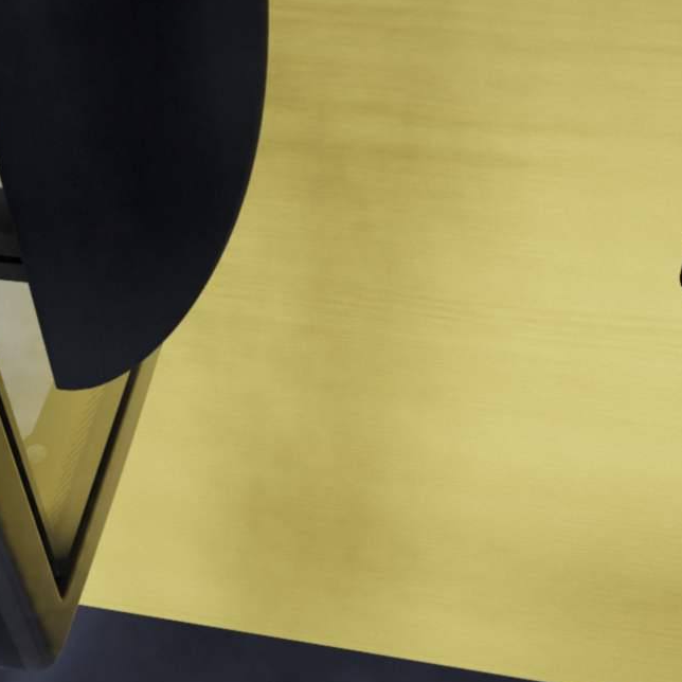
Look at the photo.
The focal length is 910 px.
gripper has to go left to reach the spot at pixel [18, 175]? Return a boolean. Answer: True
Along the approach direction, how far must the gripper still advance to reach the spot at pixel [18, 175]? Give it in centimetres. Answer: 3.1 centimetres.
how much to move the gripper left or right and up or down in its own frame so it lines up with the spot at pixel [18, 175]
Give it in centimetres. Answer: Left 3.3 centimetres, down 1.0 centimetres.
